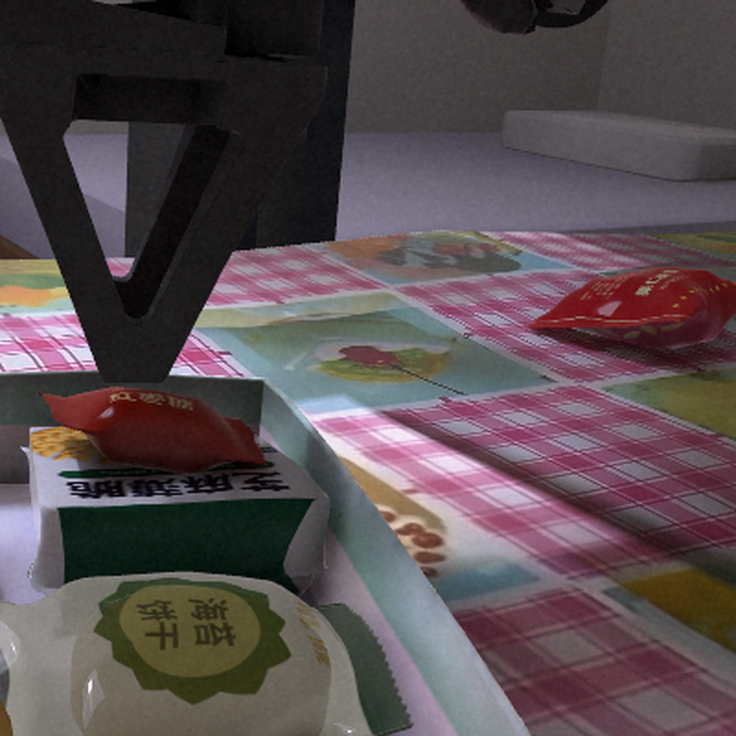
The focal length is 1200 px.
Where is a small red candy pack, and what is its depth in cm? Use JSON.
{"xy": [172, 444], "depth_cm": 27.8}
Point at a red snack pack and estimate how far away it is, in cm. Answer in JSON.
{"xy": [633, 300], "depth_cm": 50.6}
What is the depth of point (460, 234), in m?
0.676
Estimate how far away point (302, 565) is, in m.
0.273
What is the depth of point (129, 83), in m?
0.236
